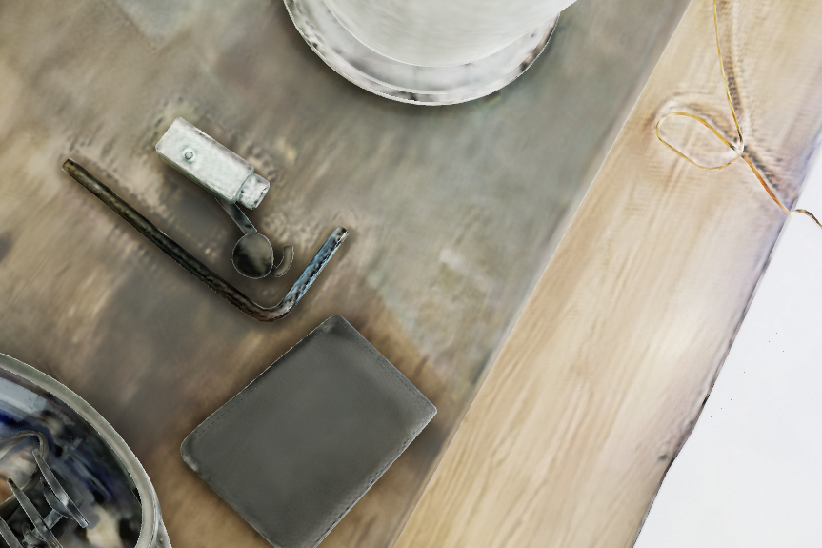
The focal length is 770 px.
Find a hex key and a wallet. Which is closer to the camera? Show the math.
Hex key: pixel (327, 253), depth ≈ 41.0 cm
Wallet: pixel (309, 470), depth ≈ 37.2 cm
Depths: 37.2 < 41.0
Answer: wallet
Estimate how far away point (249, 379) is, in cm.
39.8
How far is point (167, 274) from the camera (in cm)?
40.2
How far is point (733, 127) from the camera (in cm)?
133.3
